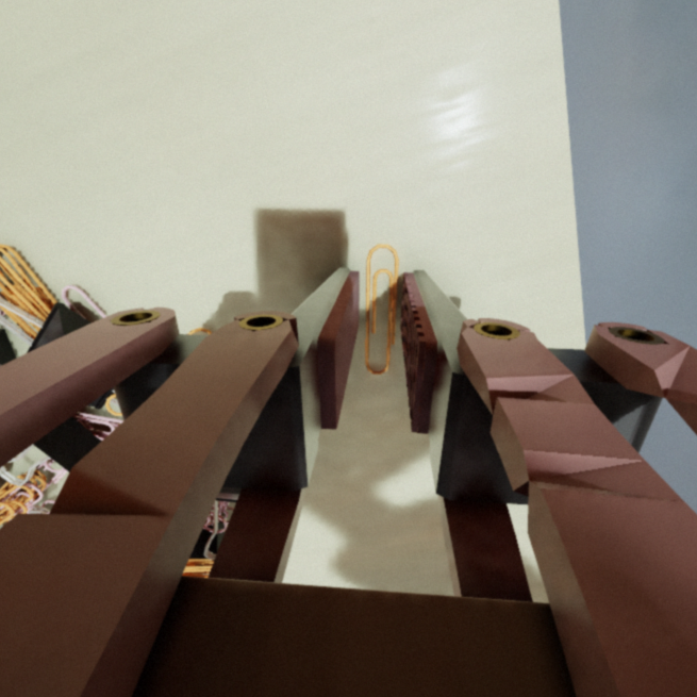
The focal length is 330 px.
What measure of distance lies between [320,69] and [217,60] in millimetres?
28

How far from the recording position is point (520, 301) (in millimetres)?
106

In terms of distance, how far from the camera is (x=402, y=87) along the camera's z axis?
0.085m

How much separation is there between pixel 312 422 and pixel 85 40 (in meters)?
0.121

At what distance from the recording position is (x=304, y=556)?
0.563ft

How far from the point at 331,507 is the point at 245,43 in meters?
0.171

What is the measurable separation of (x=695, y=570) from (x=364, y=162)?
103mm

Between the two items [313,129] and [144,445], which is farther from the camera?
[313,129]

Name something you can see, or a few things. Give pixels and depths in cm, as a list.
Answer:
- orange paper clip (390,329): 11.3 cm
- black binder clip (56,327): 11.2 cm

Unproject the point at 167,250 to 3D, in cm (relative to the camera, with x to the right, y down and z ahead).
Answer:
(-6.0, -3.3, 11.1)

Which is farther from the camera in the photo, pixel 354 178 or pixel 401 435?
pixel 401 435

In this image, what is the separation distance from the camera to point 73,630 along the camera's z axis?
0.015 m

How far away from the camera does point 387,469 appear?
143 mm

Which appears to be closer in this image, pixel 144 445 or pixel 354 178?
pixel 144 445

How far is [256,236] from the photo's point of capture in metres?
0.106

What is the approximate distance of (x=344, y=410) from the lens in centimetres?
13.2

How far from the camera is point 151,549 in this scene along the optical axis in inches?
0.70

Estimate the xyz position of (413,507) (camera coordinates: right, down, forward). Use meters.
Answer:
(0.030, 0.071, 0.150)
